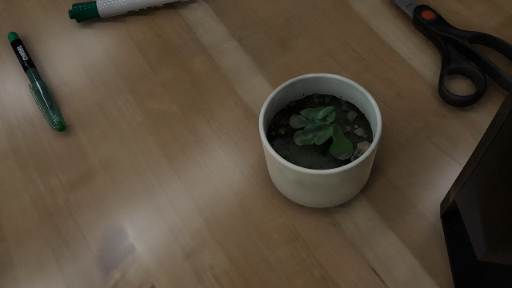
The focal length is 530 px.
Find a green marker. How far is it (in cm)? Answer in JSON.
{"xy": [27, 64], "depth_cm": 46.2}
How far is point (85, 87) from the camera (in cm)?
45.6
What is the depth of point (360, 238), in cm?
36.1
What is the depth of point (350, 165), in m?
0.328
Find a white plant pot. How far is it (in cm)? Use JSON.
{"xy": [323, 127], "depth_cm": 35.5}
